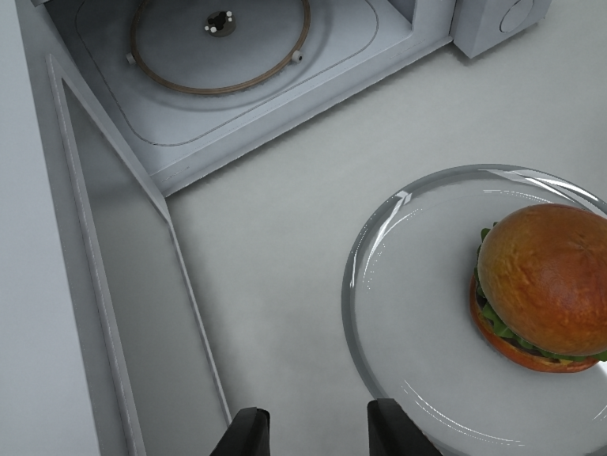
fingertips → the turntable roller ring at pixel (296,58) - 41.2cm
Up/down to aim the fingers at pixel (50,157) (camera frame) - Up
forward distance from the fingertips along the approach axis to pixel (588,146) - 36.3cm
